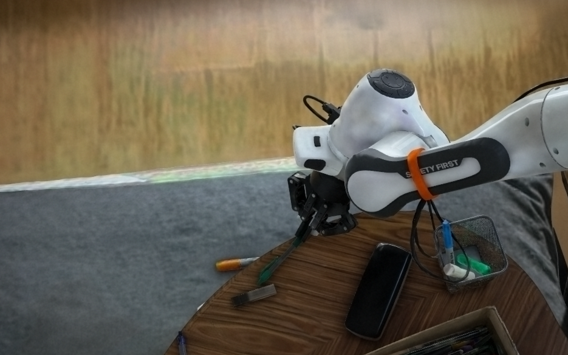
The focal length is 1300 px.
Which one is more distant from the lens: the green pen @ [271, 269] or point [505, 238]? Reply in plain English.
=> Checking the green pen @ [271, 269] against point [505, 238], the farther from the camera turns out to be point [505, 238].
Give an estimate of the distance between the black glasses case @ [381, 305] and point [106, 64]. Reply in plain English.
=> The direct distance between the black glasses case @ [381, 305] and point [106, 64] works out to 1.49 metres.
distance from the green pen @ [271, 269] to point [37, 109]? Reply in plain English.
=> The segment joining the green pen @ [271, 269] and point [37, 109] has a length of 1.38 metres.
